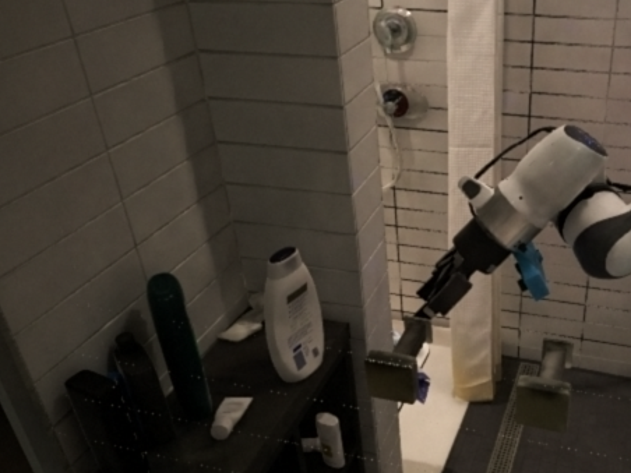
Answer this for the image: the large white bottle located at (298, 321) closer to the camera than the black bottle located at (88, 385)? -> No
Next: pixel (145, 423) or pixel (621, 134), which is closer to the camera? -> Pixel (145, 423) is the nearer one.
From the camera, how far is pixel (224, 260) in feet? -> The depth is 4.2 ft.
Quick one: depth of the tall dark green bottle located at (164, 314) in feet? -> 3.3 ft.
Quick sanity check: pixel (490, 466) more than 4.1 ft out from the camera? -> Yes
